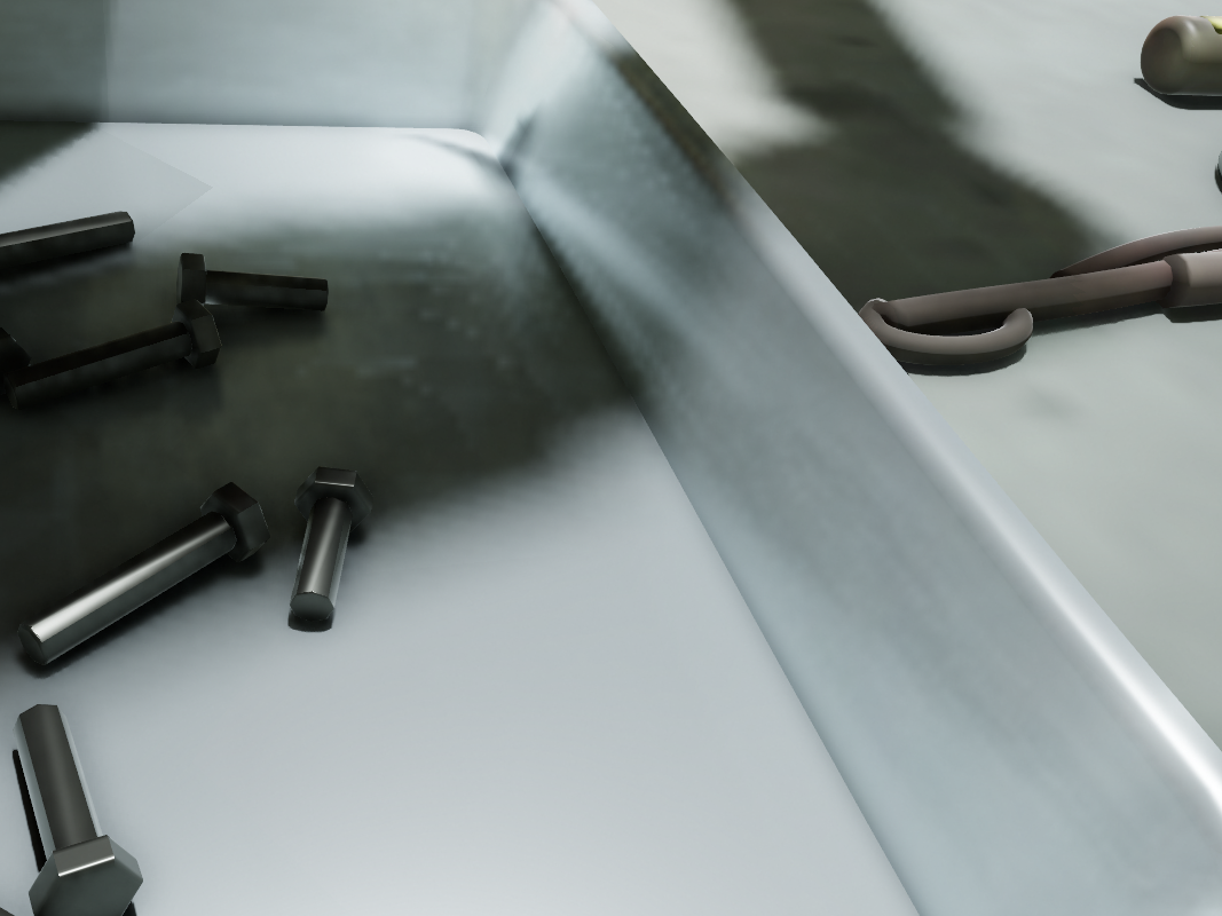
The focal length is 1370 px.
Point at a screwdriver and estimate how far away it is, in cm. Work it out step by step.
Location: (1211, 62)
Opposite edges: (1199, 94), (1201, 16)
Size in the image = √((1201 - 1199)² + (94 - 16)²) = 78 px
Real size ≈ 2.3 cm
Depth = focal length · real size / size in the image = 1370 · 2.3 / 78 = 40.4 cm
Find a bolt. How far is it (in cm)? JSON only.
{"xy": [54, 776], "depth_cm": 14.8}
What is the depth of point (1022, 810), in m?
0.150
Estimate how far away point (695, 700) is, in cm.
18.1
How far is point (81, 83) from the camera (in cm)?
28.6
